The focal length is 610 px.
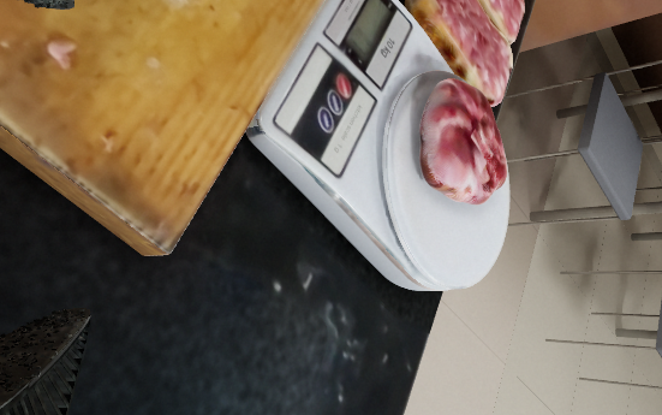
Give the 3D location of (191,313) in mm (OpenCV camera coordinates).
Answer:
(-72, 55, 315)

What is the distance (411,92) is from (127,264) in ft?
0.716

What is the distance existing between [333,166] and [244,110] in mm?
68

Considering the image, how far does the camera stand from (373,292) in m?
0.418

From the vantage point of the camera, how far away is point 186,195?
28.9 centimetres

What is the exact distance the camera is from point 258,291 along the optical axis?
1.140 ft

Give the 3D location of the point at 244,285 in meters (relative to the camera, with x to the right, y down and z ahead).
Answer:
(-0.049, 0.044, 0.341)

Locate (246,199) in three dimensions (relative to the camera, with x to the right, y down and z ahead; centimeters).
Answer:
(-4.8, -0.5, 34.7)

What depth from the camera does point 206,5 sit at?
30.8 cm

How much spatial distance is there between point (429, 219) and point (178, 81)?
0.638 ft

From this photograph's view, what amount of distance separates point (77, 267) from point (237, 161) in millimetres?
107

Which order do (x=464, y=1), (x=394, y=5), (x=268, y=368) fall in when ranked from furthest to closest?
(x=464, y=1) > (x=394, y=5) > (x=268, y=368)

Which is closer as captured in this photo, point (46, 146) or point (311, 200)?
point (46, 146)

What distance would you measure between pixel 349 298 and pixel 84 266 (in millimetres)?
179

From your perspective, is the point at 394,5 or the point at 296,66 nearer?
the point at 296,66

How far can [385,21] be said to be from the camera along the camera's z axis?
0.415m

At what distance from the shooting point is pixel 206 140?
30.0cm

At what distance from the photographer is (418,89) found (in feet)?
1.362

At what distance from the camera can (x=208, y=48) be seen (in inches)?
12.06

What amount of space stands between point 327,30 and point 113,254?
0.191 metres

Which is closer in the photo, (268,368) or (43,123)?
(43,123)

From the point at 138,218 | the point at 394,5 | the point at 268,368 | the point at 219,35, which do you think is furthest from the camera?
the point at 394,5

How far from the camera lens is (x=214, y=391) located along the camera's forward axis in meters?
0.321
